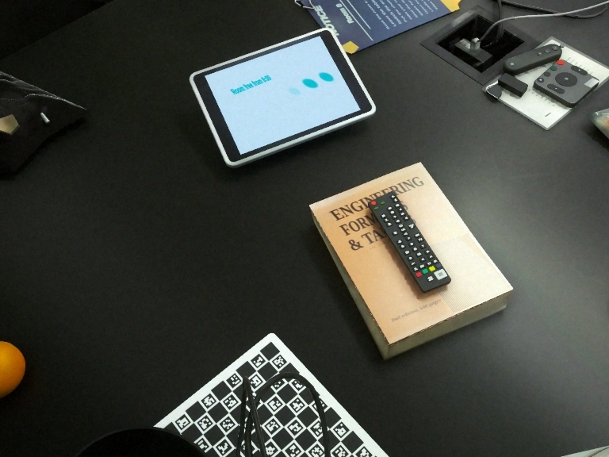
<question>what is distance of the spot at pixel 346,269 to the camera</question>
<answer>Approximately 86.6 cm</answer>
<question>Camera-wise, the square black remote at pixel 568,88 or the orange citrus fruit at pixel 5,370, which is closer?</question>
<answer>The orange citrus fruit</answer>
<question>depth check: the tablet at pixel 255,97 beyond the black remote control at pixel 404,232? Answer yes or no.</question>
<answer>Yes</answer>
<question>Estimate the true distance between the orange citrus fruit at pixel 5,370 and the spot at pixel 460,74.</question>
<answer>Approximately 85.2 cm</answer>
